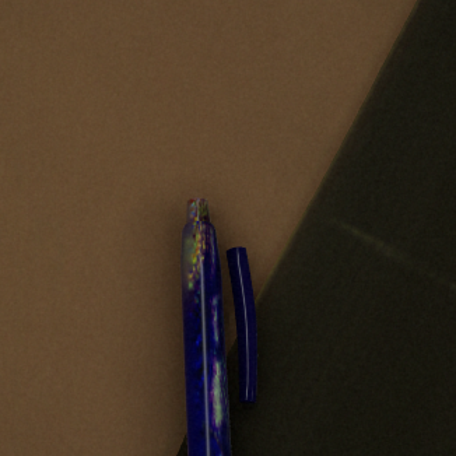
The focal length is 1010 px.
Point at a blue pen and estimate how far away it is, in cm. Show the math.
Pixel: (196, 302)
Opposite edges: (183, 353), (225, 351)
Size in pixels = √((225 − 183)² + (353 − 351)²) = 42 px
Actual size ≈ 1.1 cm
Distance = focal length × actual size / size in pixels = 1010 × 1.1 / 42 = 26.5 cm
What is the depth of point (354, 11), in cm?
30.5
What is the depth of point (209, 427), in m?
0.251
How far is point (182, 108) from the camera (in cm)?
29.6
